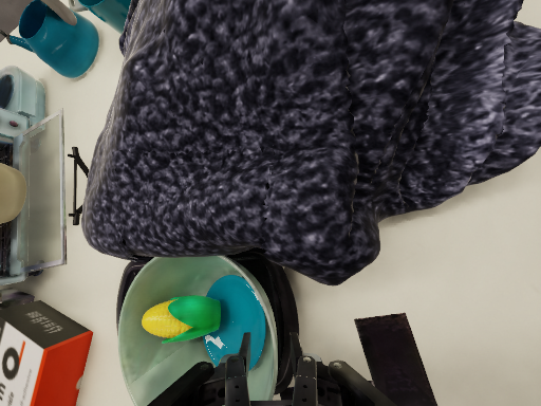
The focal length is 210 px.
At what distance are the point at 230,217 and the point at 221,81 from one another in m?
0.084

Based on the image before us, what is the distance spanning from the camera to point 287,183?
0.402ft

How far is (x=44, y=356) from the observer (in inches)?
11.40

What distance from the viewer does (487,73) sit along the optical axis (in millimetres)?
136

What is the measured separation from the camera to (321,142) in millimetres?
123

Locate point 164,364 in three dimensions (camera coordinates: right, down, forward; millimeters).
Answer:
(-114, 172, 227)

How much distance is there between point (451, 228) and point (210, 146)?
0.234 metres

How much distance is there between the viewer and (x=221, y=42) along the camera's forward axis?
0.125 m

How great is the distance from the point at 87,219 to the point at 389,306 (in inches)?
12.35

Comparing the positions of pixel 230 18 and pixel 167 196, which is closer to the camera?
pixel 230 18

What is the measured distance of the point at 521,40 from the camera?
0.148 metres

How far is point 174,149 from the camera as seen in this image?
16.0 cm

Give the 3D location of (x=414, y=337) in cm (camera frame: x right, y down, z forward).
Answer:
(14.0, 13.1, 20.6)

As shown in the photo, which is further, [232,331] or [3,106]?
[3,106]

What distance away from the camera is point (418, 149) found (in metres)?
0.162

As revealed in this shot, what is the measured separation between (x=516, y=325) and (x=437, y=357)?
0.070m

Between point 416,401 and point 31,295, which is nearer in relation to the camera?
point 416,401
